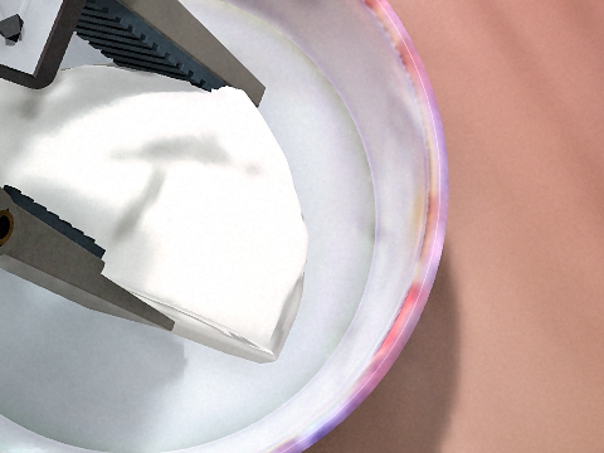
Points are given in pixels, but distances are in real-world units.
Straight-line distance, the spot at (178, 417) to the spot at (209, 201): 2 inches.
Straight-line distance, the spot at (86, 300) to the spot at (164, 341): 1 inch.
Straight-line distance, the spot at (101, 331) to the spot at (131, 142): 2 inches.
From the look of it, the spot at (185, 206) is 23 inches from the camera.
